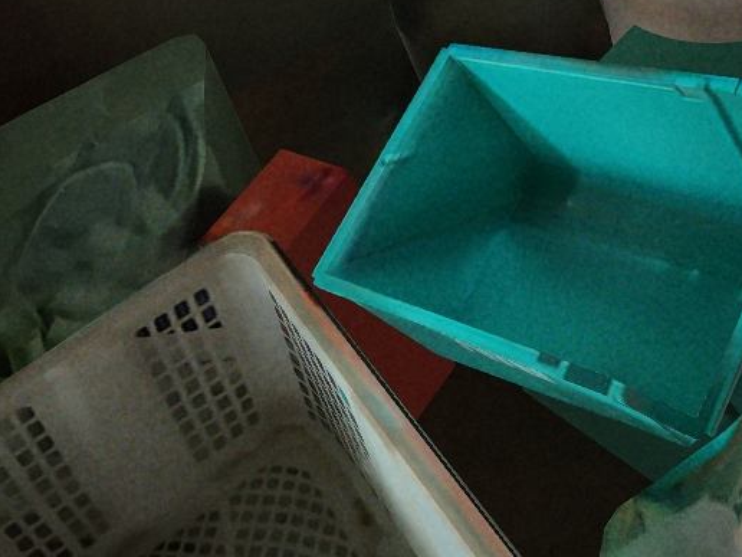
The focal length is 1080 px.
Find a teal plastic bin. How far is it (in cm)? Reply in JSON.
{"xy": [568, 236], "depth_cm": 65.9}
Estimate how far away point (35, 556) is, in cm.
66.4
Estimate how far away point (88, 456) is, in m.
0.647
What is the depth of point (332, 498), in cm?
66.7
